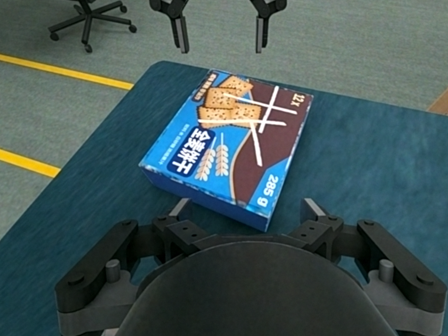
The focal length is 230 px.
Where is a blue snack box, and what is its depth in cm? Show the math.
Pixel: (245, 140)
Edge pixels: (171, 121), (290, 164)
Size in the image = √((290 − 171)² + (164 − 121)²) = 127 px
True size ≈ 14.2 cm
Distance = focal length × true size / size in the image = 230 × 14.2 / 127 = 25.7 cm
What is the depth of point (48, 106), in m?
1.373
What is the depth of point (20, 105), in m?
1.381
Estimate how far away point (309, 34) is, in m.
1.741
